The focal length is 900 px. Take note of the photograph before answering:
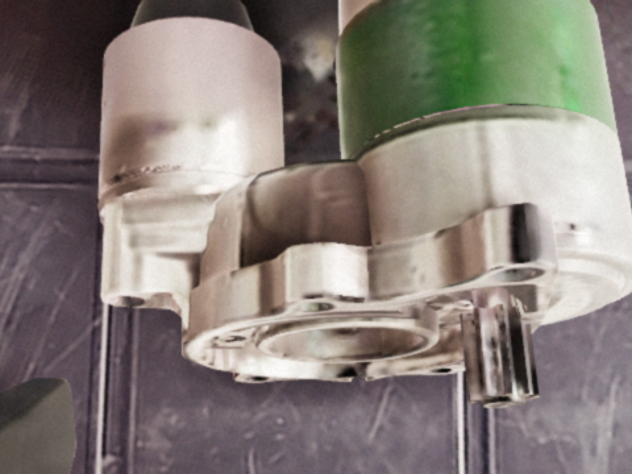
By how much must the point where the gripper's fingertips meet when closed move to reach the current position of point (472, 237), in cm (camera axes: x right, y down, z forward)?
(1.5, -2.3, 5.3)

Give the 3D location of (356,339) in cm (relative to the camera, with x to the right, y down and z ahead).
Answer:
(1.0, 2.6, 23.1)

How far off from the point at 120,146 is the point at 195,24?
0.035 m

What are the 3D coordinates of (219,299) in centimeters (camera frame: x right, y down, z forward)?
(-2.0, 1.3, 18.9)

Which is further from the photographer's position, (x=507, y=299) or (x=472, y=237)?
(x=507, y=299)

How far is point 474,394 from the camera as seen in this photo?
190mm

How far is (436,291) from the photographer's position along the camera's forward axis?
0.168m

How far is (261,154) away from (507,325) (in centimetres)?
7.2

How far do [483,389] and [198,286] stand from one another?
0.065 meters

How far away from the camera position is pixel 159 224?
20.8cm

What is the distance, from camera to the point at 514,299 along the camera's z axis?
19.3 cm

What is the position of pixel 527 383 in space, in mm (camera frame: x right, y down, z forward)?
(44, 30, 186)

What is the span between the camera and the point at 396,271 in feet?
0.568

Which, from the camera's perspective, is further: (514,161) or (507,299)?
(507,299)

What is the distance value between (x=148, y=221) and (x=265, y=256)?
35 mm

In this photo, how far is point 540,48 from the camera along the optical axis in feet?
0.600

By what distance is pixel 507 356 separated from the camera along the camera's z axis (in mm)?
187

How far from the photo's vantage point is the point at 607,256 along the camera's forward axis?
174 mm

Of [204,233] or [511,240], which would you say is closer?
[511,240]

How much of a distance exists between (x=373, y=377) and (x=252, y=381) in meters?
0.033

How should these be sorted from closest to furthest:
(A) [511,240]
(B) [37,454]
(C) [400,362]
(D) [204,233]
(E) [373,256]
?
(B) [37,454] < (A) [511,240] < (E) [373,256] < (D) [204,233] < (C) [400,362]

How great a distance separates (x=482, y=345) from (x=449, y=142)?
4.4 centimetres

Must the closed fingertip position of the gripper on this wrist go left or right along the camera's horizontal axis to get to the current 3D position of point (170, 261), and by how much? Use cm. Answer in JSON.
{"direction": "left", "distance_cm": 4.6}

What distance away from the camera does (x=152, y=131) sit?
0.212m

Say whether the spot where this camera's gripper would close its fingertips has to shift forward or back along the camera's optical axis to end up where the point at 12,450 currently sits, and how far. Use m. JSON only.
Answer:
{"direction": "back", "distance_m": 0.017}

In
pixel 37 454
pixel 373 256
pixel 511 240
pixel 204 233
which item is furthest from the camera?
pixel 204 233

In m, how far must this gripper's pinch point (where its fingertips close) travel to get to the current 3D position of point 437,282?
0.059
